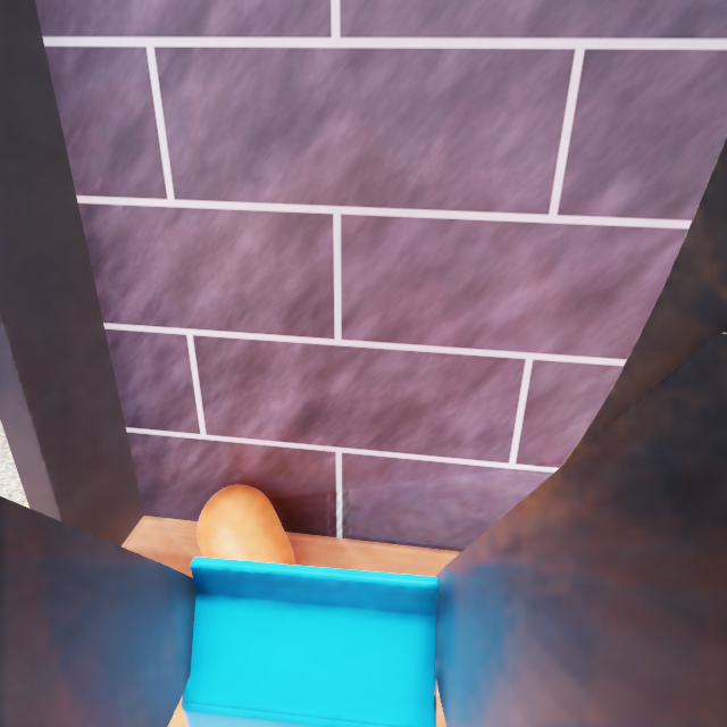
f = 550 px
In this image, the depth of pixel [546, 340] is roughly 18.5 cm.
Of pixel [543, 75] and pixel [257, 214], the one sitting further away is pixel [257, 214].
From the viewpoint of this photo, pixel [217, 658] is 9.5 cm away.
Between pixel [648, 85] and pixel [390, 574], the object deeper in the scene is pixel [648, 85].
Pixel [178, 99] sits 16.8 cm from the camera.
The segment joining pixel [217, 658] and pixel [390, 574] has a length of 3.4 cm.
